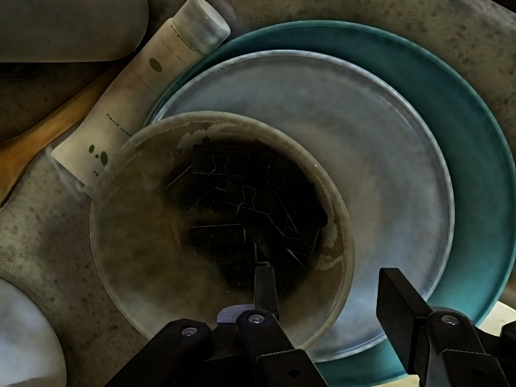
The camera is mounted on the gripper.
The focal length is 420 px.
Compute the displacement from the fingertips to the small black block at (209,163) in the end-effector frame. (Unit: centimeters) Answer in JSON. Use signs: + is right and up and forward. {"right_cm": -5.6, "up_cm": 3.1, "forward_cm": 11.0}
left or right to line up w/ the surface at (197,168)? Answer in JSON. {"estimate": "left"}
How much should the claw move across and up or down to aim at the surface at (130,2)? (Unit: centimeters) Answer in JSON. Count right and up as positive. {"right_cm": -10.6, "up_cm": 13.0}
How far must the arm move sideways so the gripper is aligned with the surface at (457,300)? (Unit: centimeters) Answer in JSON. Count right as positive. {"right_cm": 11.3}
How far forward, along the gripper's axis, is the surface at (457,300) from the tips of the jaws? (Unit: centimeters) Answer in JSON. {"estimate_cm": 10.9}
up or down in the picture so the gripper points at the surface at (197,168)
Answer in JSON. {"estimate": "up"}
